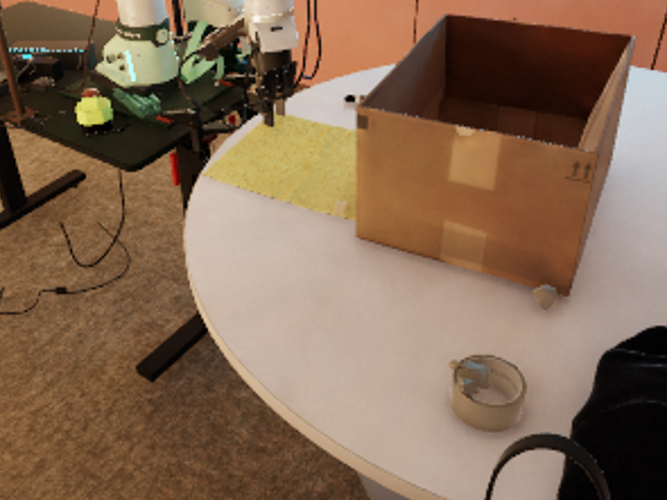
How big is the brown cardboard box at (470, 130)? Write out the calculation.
Actual span ≈ 42.5 cm
Edges: (359, 101), (610, 168)
Span in the image = √((610 - 359)² + (168 - 101)²) = 260 px
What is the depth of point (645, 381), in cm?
86.7
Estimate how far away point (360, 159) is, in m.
1.188
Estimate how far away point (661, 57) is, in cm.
244.3
